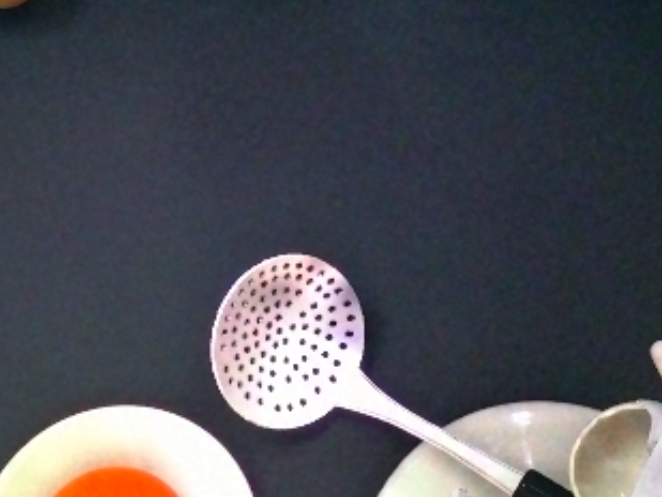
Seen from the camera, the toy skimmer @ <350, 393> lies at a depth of 14.7 inches.
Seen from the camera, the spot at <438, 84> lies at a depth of 17.0 inches.
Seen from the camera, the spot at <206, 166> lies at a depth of 16.4 inches.
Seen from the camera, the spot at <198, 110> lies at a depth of 16.7 inches.
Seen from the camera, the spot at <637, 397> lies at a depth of 15.2 inches.
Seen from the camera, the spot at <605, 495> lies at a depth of 13.4 inches.
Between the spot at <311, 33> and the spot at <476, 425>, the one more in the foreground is the spot at <476, 425>.
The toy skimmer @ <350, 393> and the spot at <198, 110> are 5.4 inches apart.
